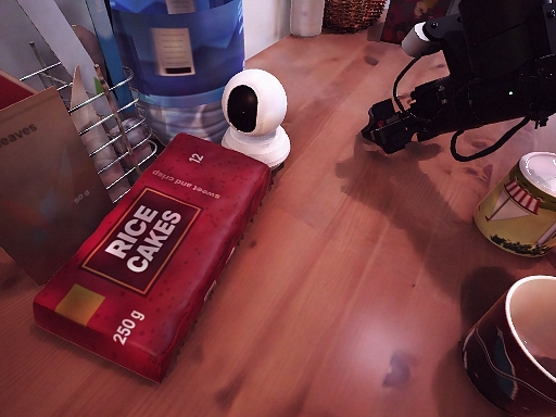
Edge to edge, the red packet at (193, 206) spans 12.1 cm.
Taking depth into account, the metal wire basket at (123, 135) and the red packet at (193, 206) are 10.3 cm apart.
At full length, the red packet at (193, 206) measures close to 22.5 cm.
